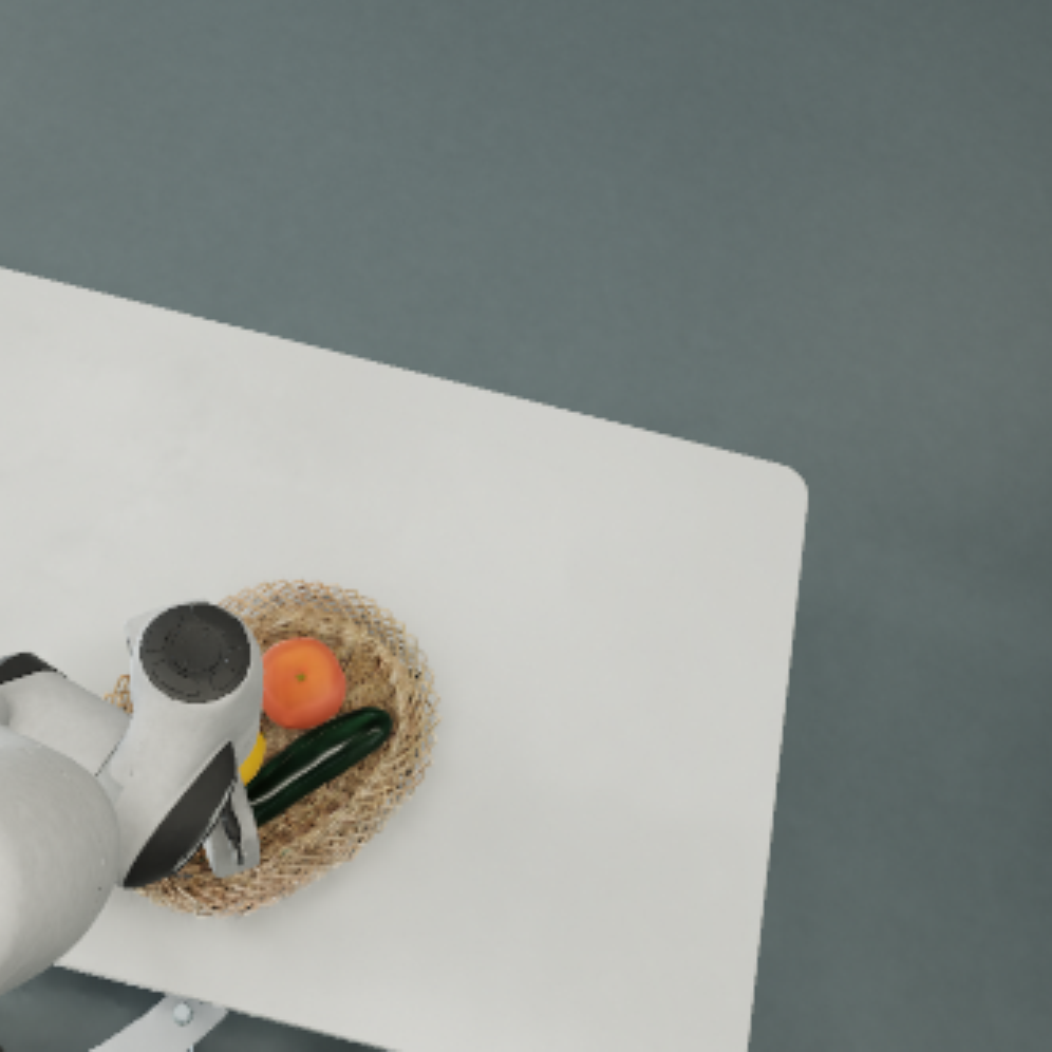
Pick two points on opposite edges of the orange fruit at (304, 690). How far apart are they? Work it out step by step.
Real span ≈ 7.4 cm
Opposite edges: (304, 637), (304, 728)
Apparent span = 728 − 637 = 91 px
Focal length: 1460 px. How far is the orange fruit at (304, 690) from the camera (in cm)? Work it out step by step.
Distance from the camera = focal length × real span ÷ apparent span = 1460 × 7.4 ÷ 91 = 118.7 cm
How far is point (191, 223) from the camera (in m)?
2.33
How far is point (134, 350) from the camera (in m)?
1.38
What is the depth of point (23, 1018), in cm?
183.1
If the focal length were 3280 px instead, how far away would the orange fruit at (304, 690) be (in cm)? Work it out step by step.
Distance from the camera = focal length × real span ÷ apparent span = 3280 × 7.4 ÷ 91 = 266.7 cm
